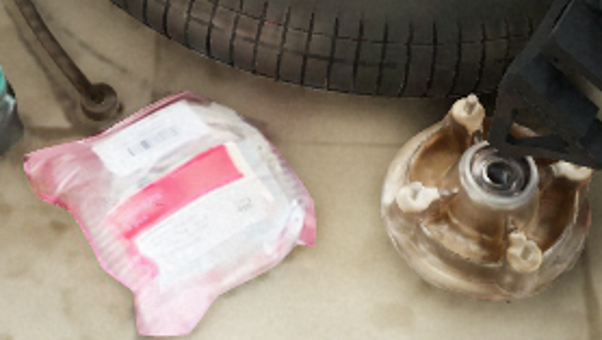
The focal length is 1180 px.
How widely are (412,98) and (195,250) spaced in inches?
7.39

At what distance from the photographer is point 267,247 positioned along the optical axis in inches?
29.54

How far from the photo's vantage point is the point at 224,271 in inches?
29.06

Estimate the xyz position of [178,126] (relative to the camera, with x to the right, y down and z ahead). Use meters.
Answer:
(-0.081, -0.029, 0.781)

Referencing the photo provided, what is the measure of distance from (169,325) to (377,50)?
220mm

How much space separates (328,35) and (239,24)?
2.29 inches

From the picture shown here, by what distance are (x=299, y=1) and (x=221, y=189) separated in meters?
0.13

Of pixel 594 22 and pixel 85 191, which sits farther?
pixel 85 191

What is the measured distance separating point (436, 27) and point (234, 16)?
0.13m

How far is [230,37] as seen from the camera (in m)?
0.78

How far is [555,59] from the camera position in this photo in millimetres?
562

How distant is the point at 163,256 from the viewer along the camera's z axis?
0.73 m

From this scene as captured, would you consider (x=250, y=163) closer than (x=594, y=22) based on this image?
No

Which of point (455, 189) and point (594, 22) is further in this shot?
point (455, 189)

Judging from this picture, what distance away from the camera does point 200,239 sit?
741mm

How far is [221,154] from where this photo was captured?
0.77 m

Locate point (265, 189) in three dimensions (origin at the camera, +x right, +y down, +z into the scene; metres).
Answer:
(-0.023, 0.013, 0.766)

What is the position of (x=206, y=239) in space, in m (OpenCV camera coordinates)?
(-0.059, 0.044, 0.742)

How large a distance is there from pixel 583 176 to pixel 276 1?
0.732 feet

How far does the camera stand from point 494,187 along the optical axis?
72.6 cm

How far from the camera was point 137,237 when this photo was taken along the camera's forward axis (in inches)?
29.17
